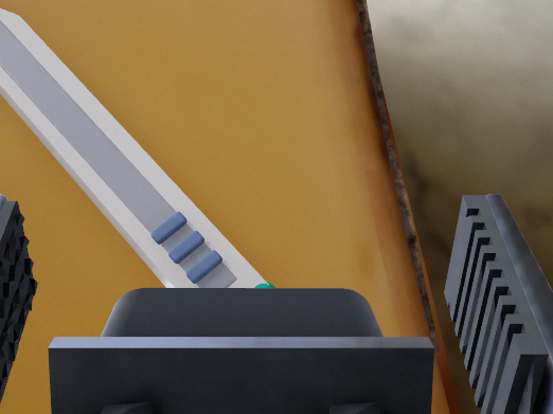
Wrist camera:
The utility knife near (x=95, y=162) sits 7.8 cm from the gripper's fingertips.
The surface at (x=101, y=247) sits 7.8 cm from the gripper's fingertips.
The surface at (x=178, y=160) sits 8.3 cm from the gripper's fingertips.
